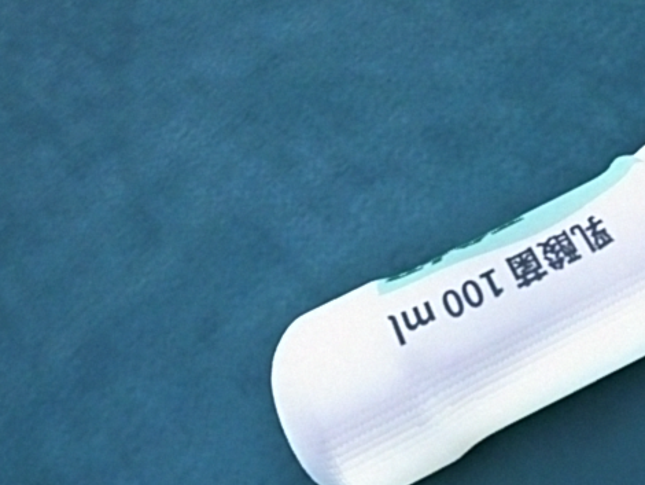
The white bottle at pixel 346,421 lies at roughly 12 cm from the camera.
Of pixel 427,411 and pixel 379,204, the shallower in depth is pixel 427,411.
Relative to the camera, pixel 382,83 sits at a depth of 20 cm.
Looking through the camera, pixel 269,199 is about 20 cm away.
